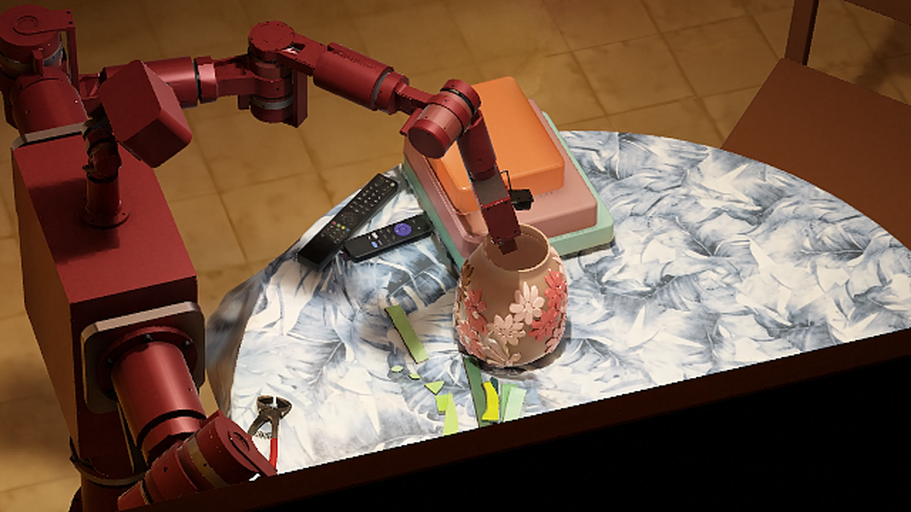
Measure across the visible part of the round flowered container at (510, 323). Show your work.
Physical span: about 16.4 cm
Edge pixels: (455, 295), (567, 295)
Span in the image = 567 - 455 = 112 px
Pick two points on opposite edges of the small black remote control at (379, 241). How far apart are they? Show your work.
Physical span: about 14.9 cm
Edge pixels: (340, 255), (431, 223)
Span in the image = sqrt((431 - 340)^2 + (255 - 223)^2) = 96 px
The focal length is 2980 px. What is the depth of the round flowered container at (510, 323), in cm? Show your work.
Distance from the camera = focal length * physical span / span in the image = 2980 * 16.4 / 112 = 436.4 cm
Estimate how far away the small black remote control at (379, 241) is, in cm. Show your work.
Distance from the camera = focal length * physical span / span in the image = 2980 * 14.9 / 96 = 462.5 cm
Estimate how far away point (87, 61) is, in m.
5.890
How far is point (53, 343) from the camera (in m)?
3.865
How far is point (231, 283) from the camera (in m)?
5.498
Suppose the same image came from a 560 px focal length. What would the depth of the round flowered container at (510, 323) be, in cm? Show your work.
Distance from the camera = focal length * physical span / span in the image = 560 * 16.4 / 112 = 82.0 cm
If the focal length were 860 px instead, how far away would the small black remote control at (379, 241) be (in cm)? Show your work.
Distance from the camera = focal length * physical span / span in the image = 860 * 14.9 / 96 = 133.5 cm
